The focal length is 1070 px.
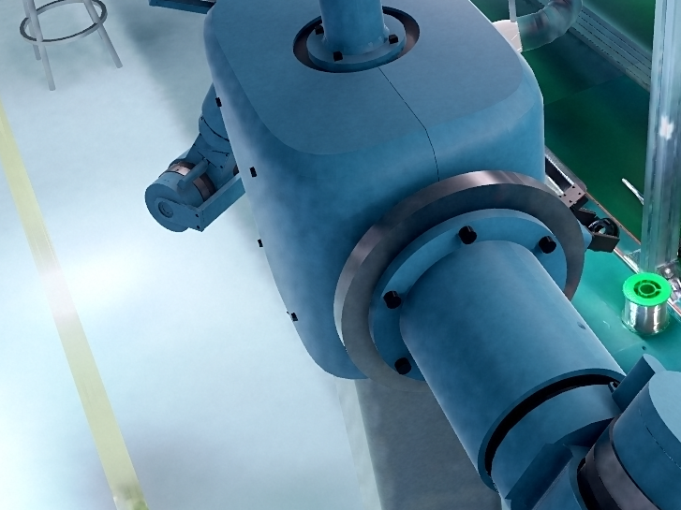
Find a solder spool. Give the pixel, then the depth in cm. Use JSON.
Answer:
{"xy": [642, 317], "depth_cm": 146.5}

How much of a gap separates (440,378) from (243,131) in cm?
22.7

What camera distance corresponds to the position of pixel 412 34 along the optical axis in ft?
2.534

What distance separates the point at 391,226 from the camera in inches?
25.66

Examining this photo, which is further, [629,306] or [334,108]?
[629,306]

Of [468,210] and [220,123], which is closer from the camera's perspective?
[468,210]

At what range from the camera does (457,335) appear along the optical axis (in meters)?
0.627

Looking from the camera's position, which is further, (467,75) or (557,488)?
(467,75)

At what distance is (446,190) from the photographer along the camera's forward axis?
0.652 meters

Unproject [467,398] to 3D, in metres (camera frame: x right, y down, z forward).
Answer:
(0.072, 0.081, 0.606)

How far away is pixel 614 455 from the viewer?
1.680 feet

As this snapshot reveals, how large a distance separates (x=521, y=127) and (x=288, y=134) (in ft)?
0.490

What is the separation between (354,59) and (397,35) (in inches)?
1.58

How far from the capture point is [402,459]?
97.8cm

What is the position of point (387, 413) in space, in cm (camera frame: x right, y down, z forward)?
(4.1, 13.8, 93.2)

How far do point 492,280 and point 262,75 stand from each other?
0.229 m

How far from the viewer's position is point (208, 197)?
1.392m

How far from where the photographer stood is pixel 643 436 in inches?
19.68
